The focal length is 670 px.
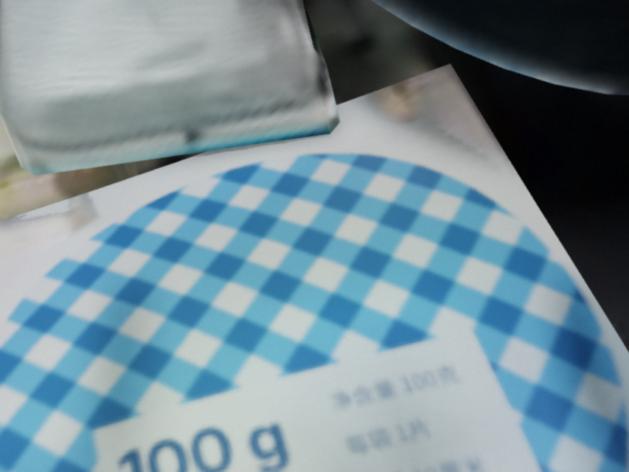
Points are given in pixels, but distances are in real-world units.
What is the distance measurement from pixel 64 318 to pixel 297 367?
0.06 m

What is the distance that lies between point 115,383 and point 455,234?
0.09 metres

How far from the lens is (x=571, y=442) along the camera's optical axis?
13.9cm

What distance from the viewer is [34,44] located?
0.18m

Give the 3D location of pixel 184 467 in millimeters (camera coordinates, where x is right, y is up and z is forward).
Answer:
(-28, -49, 142)

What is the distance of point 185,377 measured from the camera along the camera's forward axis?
15.2 centimetres

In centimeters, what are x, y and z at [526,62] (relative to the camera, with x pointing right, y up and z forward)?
(3.9, 3.2, 12.4)

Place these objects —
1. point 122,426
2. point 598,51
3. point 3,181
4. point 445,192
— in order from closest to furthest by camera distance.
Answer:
point 598,51, point 122,426, point 445,192, point 3,181

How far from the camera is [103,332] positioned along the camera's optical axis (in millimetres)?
159

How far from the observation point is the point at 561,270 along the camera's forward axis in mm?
157

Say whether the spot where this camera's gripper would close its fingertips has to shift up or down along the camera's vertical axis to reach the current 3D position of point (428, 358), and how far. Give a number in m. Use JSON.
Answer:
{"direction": "down", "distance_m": 0.025}

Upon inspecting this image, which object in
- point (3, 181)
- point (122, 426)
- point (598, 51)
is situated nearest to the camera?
point (598, 51)

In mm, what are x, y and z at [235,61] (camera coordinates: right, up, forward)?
(-20, 44, 169)

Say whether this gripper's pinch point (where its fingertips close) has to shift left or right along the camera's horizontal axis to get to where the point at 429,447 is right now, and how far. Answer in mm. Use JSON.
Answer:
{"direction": "right", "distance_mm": 26}

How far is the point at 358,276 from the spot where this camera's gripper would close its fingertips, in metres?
0.07

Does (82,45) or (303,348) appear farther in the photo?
(82,45)

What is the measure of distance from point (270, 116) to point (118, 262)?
0.179 ft

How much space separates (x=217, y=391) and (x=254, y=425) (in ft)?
0.04

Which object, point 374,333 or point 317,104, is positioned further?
point 317,104

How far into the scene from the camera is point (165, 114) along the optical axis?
0.17m

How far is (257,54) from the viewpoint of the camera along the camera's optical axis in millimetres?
170

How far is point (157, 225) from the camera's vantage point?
17.4cm

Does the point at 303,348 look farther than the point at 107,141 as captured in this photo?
No

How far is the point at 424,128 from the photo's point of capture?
181 mm

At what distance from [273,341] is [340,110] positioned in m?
0.07

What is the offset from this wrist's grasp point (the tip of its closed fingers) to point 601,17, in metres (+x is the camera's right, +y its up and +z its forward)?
(0.047, 0.037, 0.011)

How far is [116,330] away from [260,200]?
0.05m
